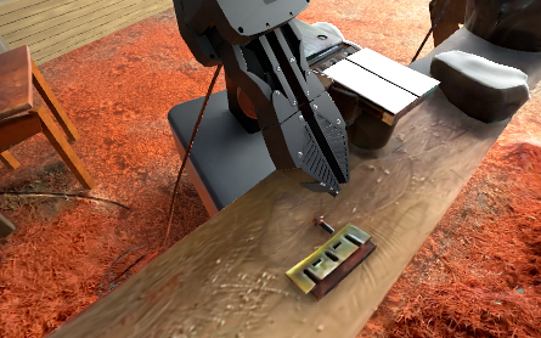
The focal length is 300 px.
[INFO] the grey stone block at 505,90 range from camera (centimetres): 36
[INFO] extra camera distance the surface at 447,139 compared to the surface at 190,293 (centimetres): 13
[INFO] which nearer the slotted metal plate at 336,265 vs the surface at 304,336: surface at 304,336
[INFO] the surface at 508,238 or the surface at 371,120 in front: surface at 371,120
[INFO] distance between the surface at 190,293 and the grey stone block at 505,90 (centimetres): 41
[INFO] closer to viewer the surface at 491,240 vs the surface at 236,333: surface at 236,333
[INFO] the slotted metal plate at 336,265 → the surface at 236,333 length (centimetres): 10
